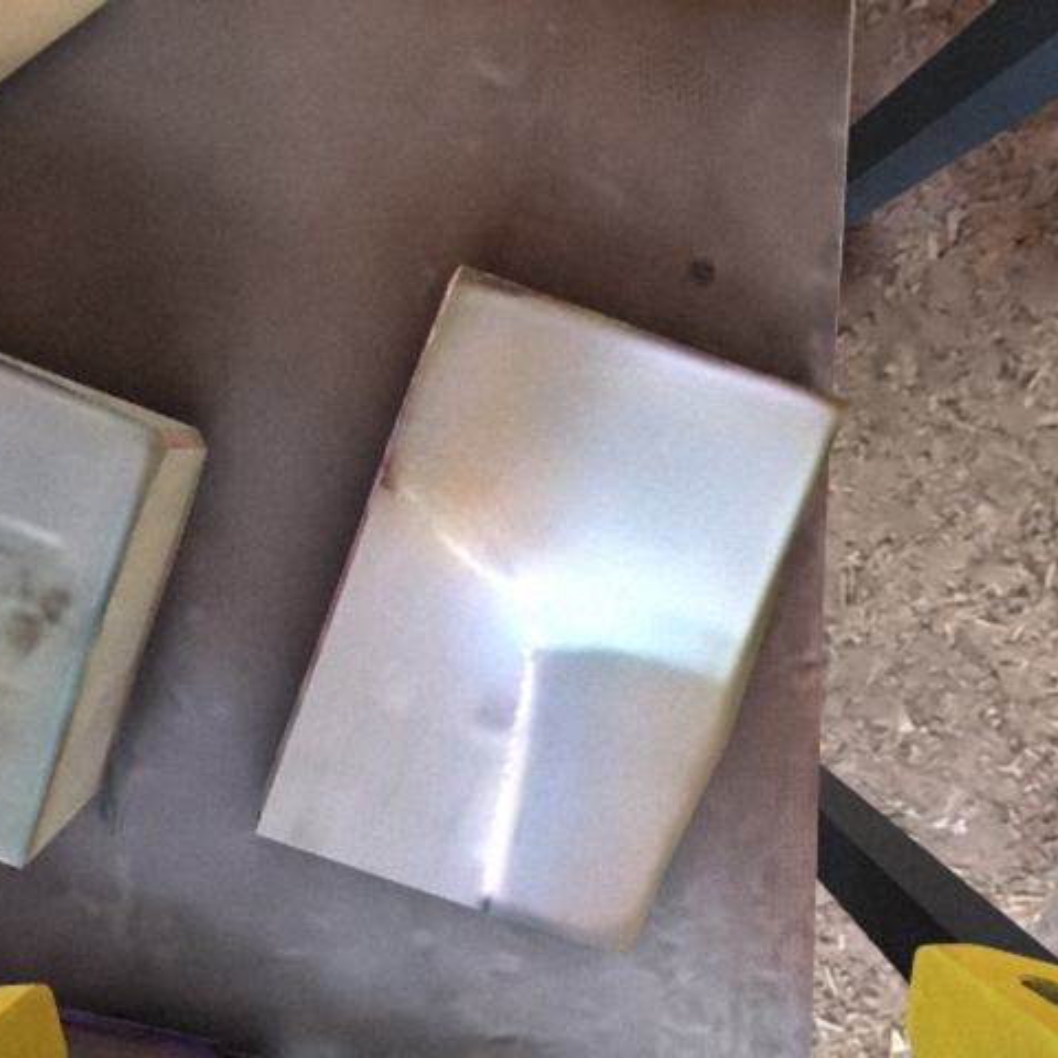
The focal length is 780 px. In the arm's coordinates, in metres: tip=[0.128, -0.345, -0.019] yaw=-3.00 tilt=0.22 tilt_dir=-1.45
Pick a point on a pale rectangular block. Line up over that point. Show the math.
Pale rectangular block: pixel (640, 556)
Going straight down, the gripper lands at: (467, 755)
Gap right in the picture ≈ 0.037 m
Gap up in the picture ≈ 0.039 m
Picture right, in the arm's axes = (cos(yaw), sin(yaw)) = (cos(-3.00), sin(-3.00)) = (-0.990, -0.141)
Picture up, in the arm's axes = (-sin(yaw), cos(yaw)) = (0.141, -0.990)
Move = gap right * picture right + gap up * picture up = 0.037 * (-0.990, -0.141) + 0.039 * (0.141, -0.990) = (-0.031, -0.044) m
New position = tip + move = (0.128, -0.345) + (-0.031, -0.044) = (0.097, -0.389) m
Length of the move = sqrt((-0.031)^2 + (-0.044)^2) = 0.054 m
Lined up already (within 0.02 m)? 0.054 >= 0.02, so no
